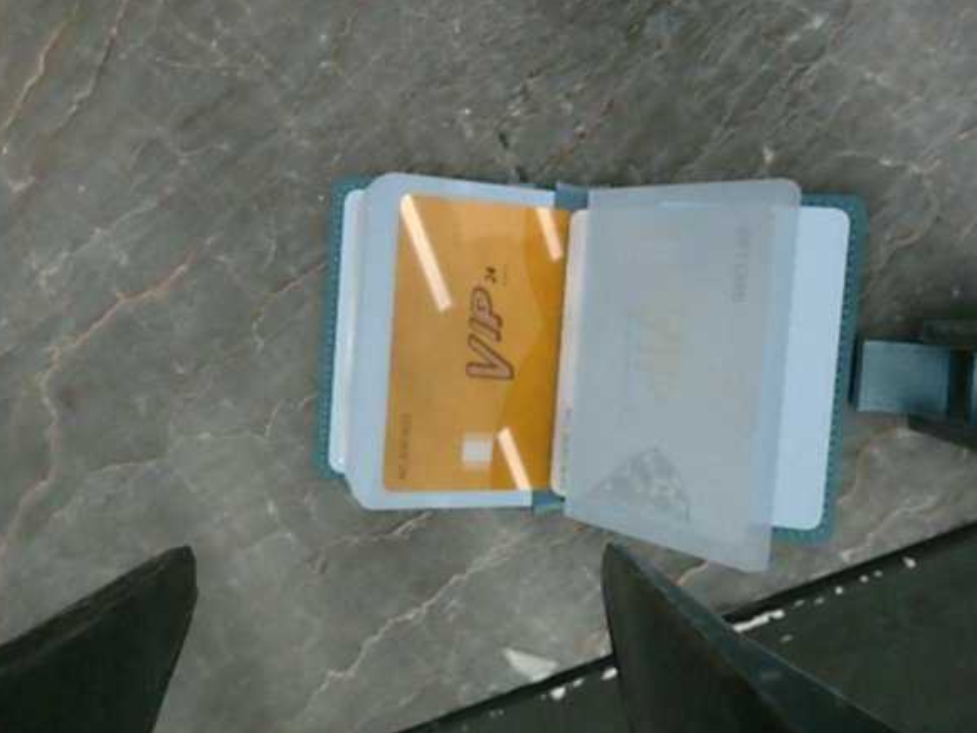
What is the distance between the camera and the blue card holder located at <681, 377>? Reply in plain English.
Depth: 156 mm.
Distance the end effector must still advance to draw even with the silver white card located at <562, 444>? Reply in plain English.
That'd be 53 mm.
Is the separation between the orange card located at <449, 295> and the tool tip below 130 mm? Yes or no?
Yes
